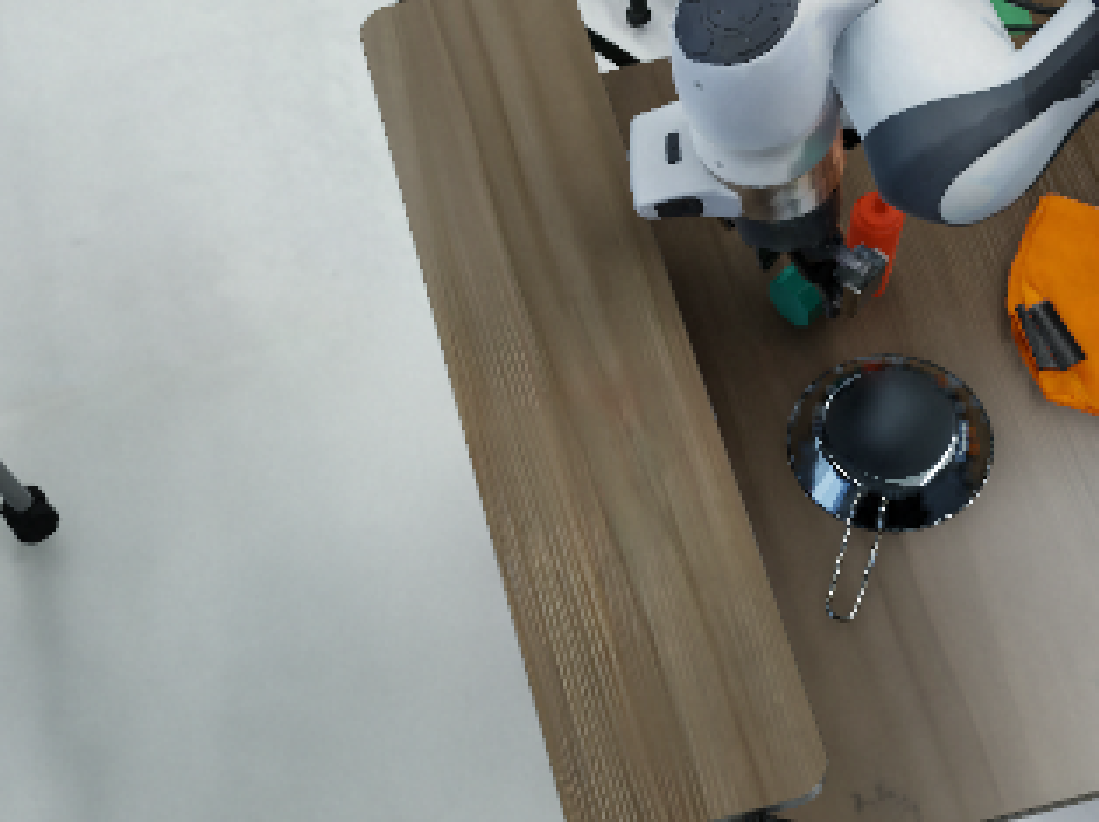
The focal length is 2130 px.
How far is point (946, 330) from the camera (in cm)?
146.1
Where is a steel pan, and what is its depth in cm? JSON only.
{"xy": [908, 431], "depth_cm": 139.9}
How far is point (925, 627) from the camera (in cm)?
135.8
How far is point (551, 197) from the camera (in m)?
1.389
